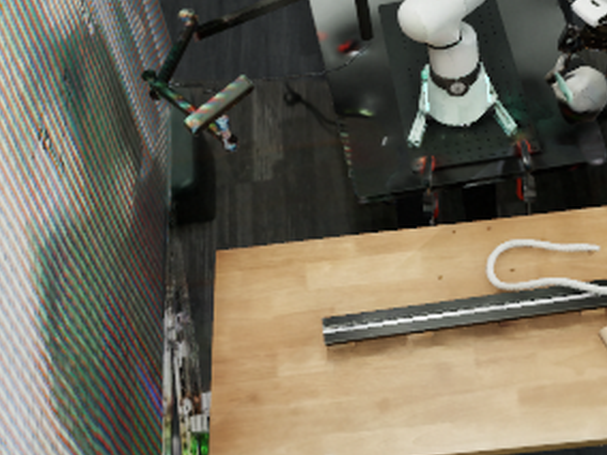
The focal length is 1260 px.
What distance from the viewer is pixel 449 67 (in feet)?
9.437

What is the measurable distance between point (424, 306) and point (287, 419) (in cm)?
38.1

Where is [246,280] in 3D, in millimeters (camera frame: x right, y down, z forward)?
(-130, 124, 2912)

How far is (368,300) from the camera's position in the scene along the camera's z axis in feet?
9.250

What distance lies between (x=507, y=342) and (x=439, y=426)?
0.247 metres

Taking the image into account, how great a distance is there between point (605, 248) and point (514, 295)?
0.266 m

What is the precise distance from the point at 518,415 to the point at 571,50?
76.3 cm

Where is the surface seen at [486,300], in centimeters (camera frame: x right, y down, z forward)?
(39.2, 15.6, 269.7)

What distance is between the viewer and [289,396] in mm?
2694

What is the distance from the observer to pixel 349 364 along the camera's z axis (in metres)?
2.720

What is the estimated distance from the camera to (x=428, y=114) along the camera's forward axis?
3.035 metres

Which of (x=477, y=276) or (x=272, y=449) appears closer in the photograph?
(x=272, y=449)

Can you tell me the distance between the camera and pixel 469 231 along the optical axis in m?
2.894

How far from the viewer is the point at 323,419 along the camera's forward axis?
2643 millimetres

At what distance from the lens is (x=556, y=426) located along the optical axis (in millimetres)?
2540

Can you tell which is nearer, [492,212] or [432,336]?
[432,336]

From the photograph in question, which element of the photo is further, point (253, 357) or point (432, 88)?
point (432, 88)
